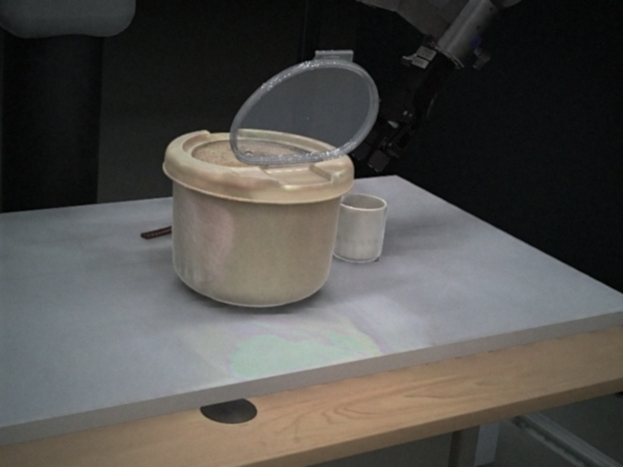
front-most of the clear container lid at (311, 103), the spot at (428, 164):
The clear container lid at (311, 103).
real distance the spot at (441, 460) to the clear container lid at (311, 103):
0.59 m.
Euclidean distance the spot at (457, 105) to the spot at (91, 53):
1.60 m.
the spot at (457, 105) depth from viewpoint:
3.12 m.
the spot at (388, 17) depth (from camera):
3.30 m.
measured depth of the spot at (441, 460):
1.65 m.
